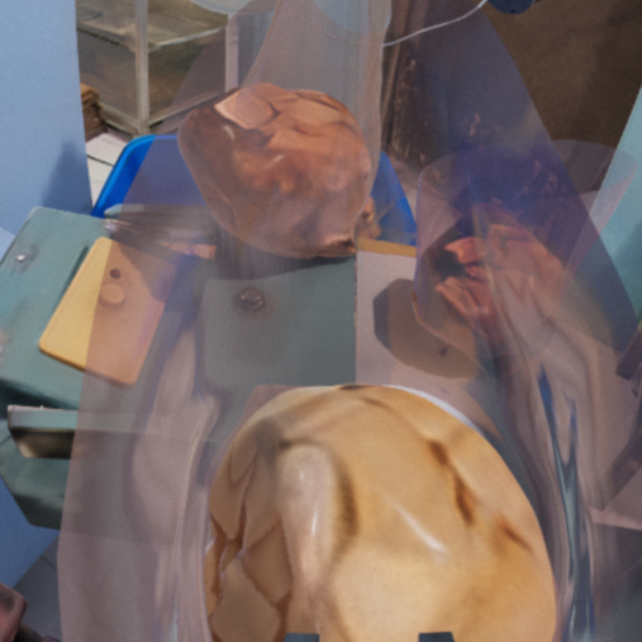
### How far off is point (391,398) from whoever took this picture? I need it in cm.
18.7

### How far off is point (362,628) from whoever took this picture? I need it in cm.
13.6

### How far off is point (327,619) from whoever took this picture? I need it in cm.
13.0

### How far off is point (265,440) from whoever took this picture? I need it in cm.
16.2

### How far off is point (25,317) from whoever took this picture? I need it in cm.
37.9

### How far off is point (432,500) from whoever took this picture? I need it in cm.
15.4

